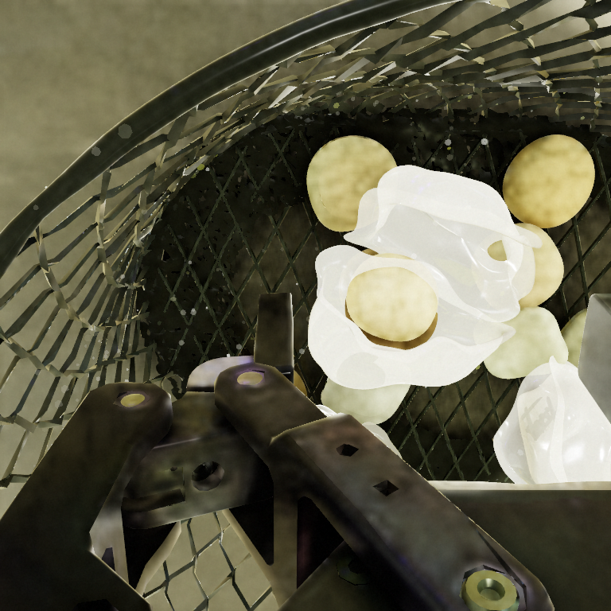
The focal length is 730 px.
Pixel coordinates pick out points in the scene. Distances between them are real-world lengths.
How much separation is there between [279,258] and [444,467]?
0.283ft

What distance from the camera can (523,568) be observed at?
0.076 meters

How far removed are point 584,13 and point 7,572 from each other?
98 mm

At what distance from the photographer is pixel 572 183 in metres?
0.189

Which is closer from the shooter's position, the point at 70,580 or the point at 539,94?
the point at 70,580

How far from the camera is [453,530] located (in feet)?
0.266

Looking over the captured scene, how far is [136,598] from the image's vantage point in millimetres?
77

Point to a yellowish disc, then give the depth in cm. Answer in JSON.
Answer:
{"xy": [554, 178], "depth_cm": 18.8}

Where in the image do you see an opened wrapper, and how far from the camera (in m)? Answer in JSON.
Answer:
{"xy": [414, 225], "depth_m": 0.191}

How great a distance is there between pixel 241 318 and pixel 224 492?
0.096 metres

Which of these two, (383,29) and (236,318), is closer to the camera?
(383,29)

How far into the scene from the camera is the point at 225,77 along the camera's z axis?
0.079 meters

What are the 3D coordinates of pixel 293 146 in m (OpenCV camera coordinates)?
(-0.003, -0.041, 0.189)

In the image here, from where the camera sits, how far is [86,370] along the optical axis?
15.4 cm

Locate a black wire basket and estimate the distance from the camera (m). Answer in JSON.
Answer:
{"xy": [306, 31], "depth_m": 0.078}

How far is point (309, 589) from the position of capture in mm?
82

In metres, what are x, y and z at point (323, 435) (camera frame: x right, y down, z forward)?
(0.002, 0.017, 0.098)

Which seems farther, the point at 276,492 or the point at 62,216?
the point at 62,216

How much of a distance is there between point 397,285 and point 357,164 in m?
0.033

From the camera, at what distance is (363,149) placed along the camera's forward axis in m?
0.184
